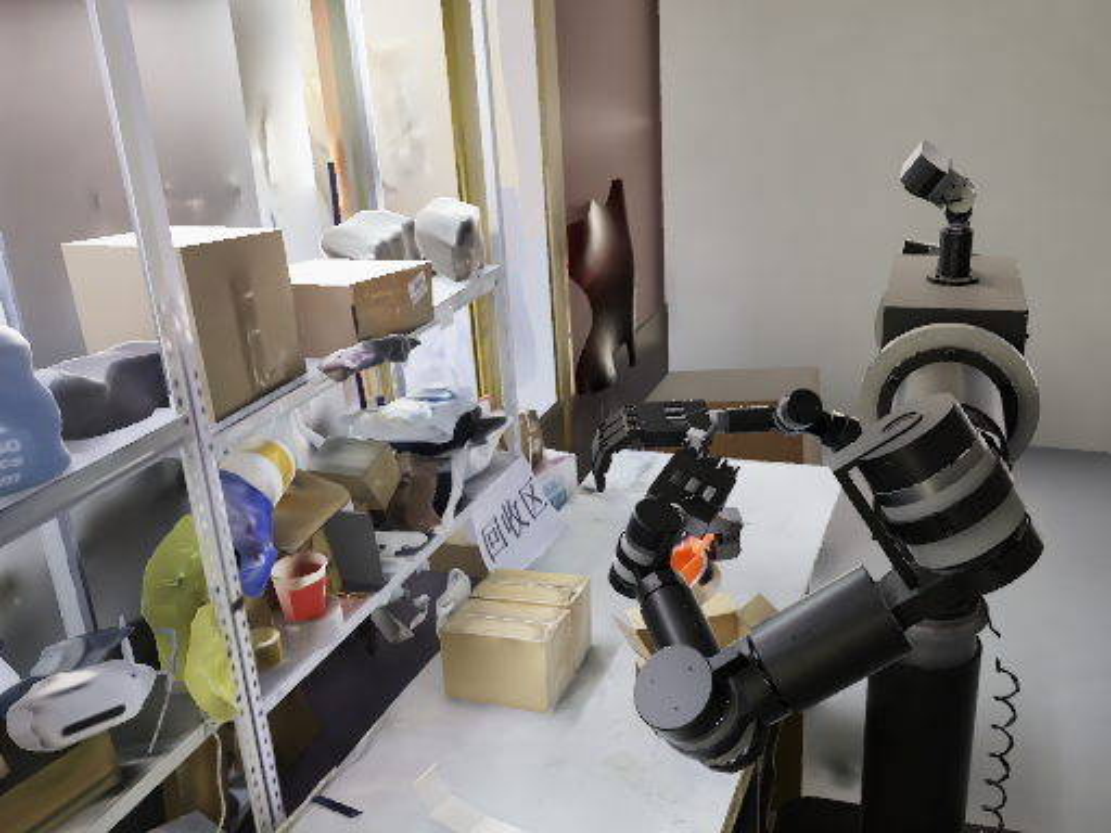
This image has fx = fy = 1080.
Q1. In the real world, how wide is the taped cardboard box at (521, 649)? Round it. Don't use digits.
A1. Twenty-three centimetres.

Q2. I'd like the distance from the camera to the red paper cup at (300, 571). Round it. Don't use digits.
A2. One hundred seventy-seven centimetres.

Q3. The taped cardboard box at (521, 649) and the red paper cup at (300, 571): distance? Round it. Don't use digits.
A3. Thirty-nine centimetres.

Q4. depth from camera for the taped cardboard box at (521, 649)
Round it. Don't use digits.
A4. One hundred eighty-two centimetres.

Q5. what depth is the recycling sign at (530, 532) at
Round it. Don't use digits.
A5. Two hundred forty centimetres.

